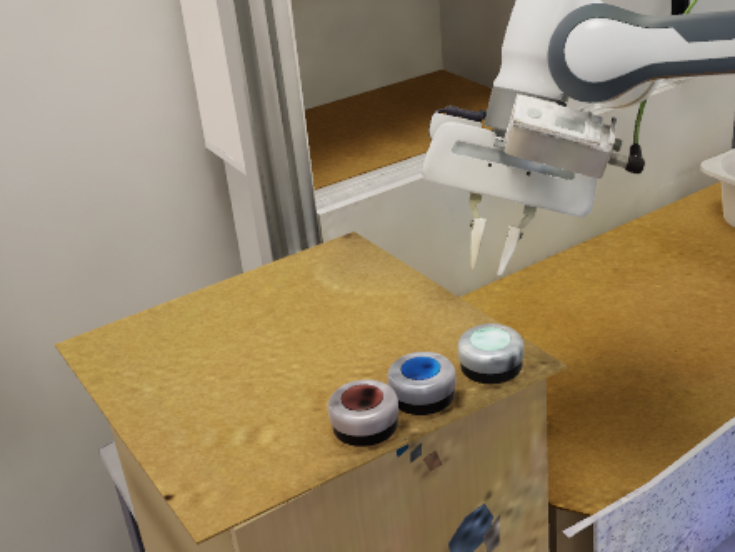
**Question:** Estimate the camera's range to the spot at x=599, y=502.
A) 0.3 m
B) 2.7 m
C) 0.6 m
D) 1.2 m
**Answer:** D

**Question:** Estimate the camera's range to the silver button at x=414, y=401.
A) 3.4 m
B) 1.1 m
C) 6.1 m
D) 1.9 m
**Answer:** B

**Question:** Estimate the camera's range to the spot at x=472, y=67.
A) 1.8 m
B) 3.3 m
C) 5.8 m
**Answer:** A

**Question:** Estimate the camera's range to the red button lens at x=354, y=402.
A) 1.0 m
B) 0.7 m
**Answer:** A

